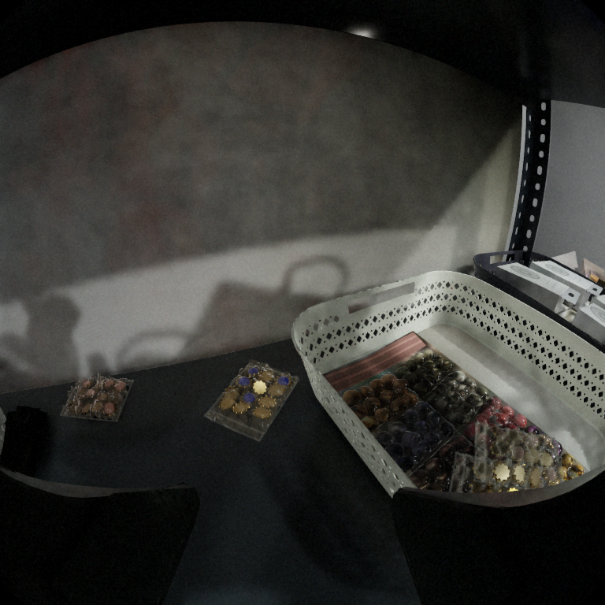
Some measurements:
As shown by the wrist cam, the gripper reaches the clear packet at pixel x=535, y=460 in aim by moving down.
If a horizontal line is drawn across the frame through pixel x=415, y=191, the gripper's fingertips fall below it.
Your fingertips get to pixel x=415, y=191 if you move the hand 145 mm right, 160 mm up and 266 mm forward.
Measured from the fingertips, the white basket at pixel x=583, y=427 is 316 mm away.
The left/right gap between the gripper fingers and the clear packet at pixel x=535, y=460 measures 171 mm right.
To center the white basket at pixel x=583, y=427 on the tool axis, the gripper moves 298 mm right and 77 mm down.
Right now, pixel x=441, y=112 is 405 mm from the gripper tips.
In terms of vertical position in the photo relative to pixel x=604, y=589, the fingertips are further up.
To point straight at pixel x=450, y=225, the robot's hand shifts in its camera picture up.
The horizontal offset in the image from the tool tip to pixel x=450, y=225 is 220 mm right.
